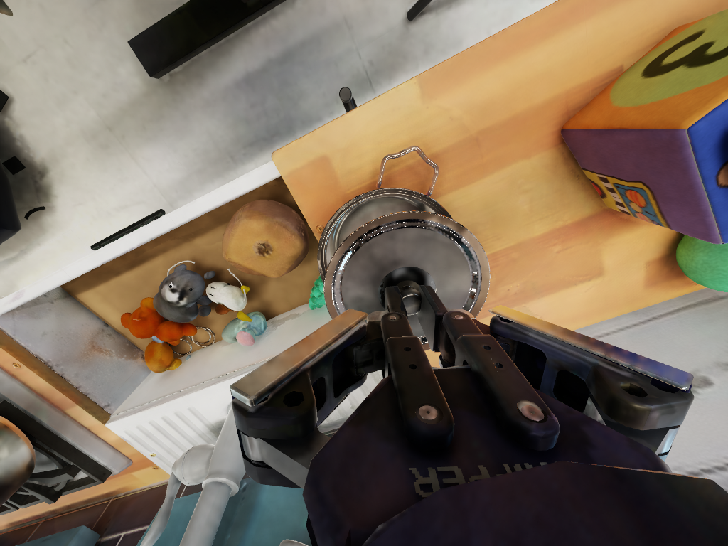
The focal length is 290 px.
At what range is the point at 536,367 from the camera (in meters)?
0.11

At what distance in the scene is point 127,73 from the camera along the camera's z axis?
2.119 feet

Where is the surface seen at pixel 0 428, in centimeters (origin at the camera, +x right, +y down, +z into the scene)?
(-32.6, 13.9, 25.7)

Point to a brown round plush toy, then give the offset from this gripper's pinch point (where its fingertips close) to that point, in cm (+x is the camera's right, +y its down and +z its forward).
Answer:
[273,254], offset (-11.1, -3.3, 9.9)

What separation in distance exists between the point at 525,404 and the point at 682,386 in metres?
0.05

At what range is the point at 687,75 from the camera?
0.14 m

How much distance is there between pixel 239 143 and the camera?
714mm

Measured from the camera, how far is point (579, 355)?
9.6 cm

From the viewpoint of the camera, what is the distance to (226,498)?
0.786ft

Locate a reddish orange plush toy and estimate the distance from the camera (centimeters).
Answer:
[166, 332], 32.8 centimeters

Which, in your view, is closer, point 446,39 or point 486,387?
point 486,387

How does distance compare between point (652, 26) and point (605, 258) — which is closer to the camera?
point (652, 26)

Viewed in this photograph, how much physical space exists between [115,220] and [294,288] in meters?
0.76

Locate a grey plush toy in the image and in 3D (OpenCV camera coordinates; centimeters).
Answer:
(173, 298), at (-19.6, 2.7, 29.6)

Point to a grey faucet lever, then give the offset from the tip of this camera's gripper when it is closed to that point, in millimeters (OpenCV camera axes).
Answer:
(197, 467), offset (-178, 162, 92)

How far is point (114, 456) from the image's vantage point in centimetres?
34.1

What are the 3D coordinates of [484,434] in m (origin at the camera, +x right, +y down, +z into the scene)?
(0.030, 0.040, 0.071)

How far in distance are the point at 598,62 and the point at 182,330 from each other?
1.433 ft

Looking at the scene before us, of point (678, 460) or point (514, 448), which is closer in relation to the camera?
point (514, 448)

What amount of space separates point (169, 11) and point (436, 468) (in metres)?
0.90

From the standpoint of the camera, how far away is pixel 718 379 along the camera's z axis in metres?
0.19
